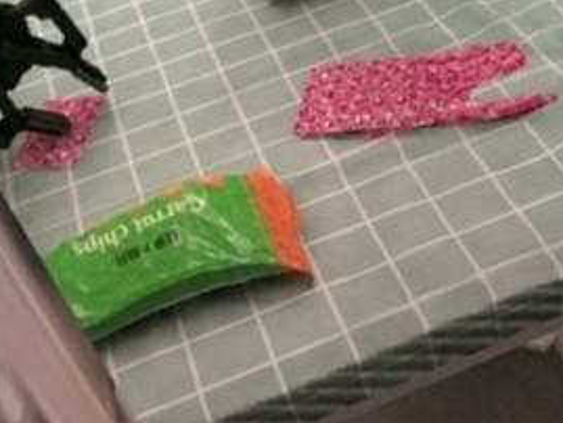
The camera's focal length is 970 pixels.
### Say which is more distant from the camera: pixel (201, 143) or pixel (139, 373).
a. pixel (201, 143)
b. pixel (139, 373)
a

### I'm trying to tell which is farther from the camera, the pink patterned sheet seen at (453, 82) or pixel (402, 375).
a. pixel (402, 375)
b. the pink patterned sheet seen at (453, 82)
b

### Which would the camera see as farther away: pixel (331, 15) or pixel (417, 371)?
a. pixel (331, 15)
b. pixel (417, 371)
a

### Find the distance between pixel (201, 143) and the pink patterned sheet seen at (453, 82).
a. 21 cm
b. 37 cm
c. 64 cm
a

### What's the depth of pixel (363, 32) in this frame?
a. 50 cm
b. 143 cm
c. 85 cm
c

